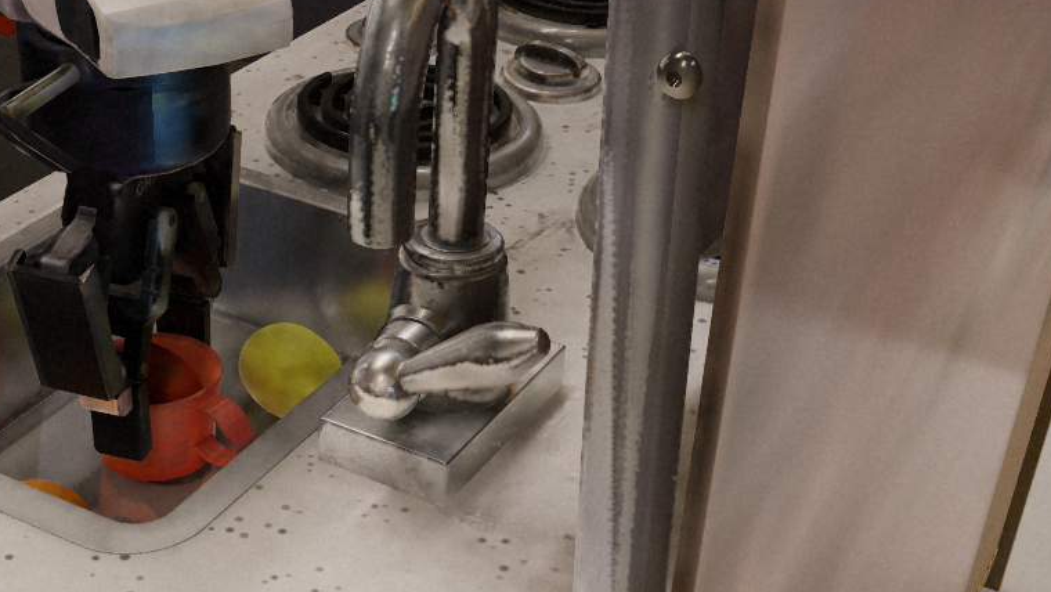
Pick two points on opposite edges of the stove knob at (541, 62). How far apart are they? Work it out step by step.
Actual span ≈ 4.2 cm
Edge pixels: (513, 57), (589, 72)
Span in pixels = √((589 - 513)² + (72 - 57)²) = 77 px
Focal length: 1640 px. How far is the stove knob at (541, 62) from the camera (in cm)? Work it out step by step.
Depth = focal length · actual span / span in pixels = 1640 · 4.2 / 77 = 89.5 cm
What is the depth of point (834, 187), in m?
0.38
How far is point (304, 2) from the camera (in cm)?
249.3
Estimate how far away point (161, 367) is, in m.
0.65
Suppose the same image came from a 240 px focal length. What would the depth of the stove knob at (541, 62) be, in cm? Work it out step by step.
Depth = focal length · actual span / span in pixels = 240 · 4.2 / 77 = 13.1 cm
